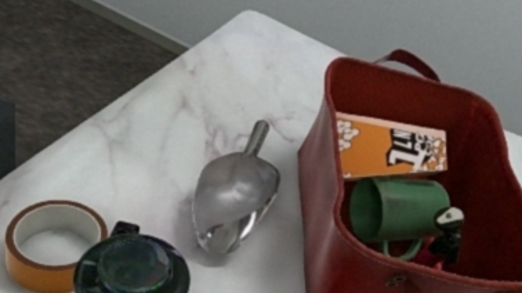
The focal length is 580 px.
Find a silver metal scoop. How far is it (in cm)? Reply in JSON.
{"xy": [234, 212], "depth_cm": 76.8}
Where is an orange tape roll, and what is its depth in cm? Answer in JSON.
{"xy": [68, 219], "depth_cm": 65.0}
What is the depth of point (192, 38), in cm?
221.0
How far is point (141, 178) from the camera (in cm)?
75.7
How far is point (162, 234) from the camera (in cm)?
70.4
